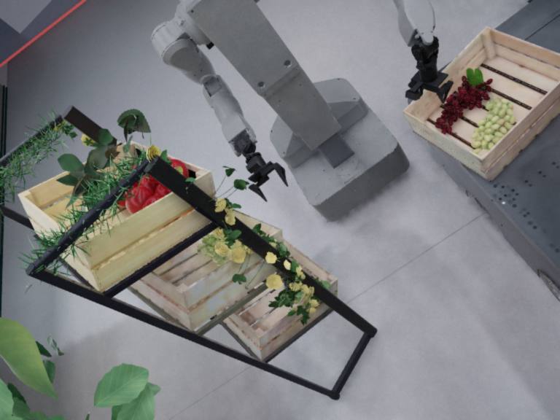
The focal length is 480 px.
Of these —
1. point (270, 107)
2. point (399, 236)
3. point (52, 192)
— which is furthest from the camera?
point (270, 107)

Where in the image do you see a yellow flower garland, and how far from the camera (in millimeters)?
(230, 220), 1237 millimeters

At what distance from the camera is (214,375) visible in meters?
2.419

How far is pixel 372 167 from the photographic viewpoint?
2190 mm

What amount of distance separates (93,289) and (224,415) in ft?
4.803

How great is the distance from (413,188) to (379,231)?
26.6 cm

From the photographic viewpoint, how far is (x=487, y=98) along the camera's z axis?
1.734 meters

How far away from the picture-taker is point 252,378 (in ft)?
7.539

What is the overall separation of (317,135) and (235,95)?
1443mm

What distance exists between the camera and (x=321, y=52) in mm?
3086

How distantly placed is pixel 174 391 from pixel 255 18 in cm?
190.0

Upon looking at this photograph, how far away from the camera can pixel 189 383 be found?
2473mm

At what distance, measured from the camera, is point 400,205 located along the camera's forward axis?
2.297 metres

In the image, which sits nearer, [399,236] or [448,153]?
[448,153]

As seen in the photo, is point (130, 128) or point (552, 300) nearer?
point (130, 128)

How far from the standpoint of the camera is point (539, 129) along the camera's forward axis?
5.230 ft

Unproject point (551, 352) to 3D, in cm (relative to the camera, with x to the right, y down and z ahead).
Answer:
(97.9, 51.4, 172.0)

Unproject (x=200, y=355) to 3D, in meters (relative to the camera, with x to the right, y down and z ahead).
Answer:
(-0.417, 0.767, 2.515)
